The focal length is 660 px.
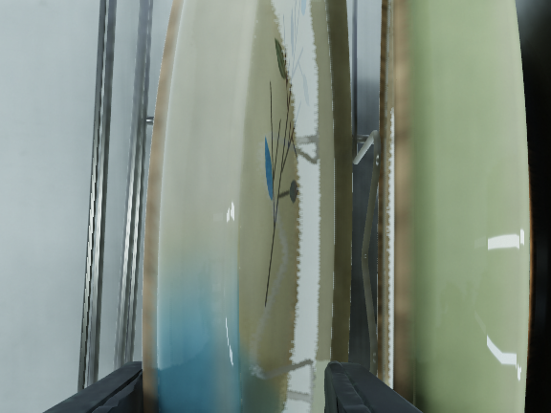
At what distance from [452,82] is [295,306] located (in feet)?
0.282

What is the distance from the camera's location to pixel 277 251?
137 millimetres

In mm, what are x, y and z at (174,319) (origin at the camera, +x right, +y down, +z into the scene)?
(-12, 14, 81)

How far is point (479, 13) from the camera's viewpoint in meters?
0.091

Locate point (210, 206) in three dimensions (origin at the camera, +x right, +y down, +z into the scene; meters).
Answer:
(-0.008, 0.000, 0.078)

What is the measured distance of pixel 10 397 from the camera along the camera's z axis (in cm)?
26.0

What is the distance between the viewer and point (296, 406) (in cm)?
16.7

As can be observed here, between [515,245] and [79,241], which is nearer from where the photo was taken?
[515,245]

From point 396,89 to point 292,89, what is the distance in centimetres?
5.9

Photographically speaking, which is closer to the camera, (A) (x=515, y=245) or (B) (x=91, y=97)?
(A) (x=515, y=245)

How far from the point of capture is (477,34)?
0.090 metres

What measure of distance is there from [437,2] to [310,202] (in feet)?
0.325

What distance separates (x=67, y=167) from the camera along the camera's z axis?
27.5cm

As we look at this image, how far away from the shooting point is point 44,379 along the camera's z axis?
264mm

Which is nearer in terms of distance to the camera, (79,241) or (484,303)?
(484,303)

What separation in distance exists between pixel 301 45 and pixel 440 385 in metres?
0.107

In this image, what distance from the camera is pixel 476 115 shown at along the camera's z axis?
0.283 feet
